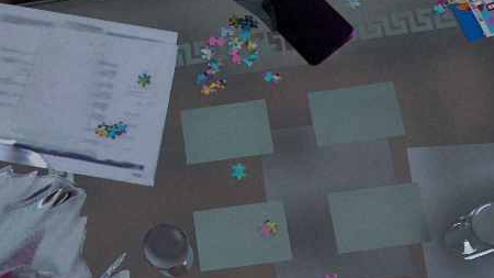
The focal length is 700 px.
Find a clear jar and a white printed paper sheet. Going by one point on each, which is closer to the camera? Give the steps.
Clear jar: at (460, 245), depth ≈ 86.3 cm
White printed paper sheet: at (83, 76), depth ≈ 104.1 cm
Comparison: 86.3 < 104.1
Closer: clear jar
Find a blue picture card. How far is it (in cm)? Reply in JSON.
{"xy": [463, 14], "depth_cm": 102.2}
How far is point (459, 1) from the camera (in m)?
1.030
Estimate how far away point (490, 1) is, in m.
1.024
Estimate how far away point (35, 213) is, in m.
0.930
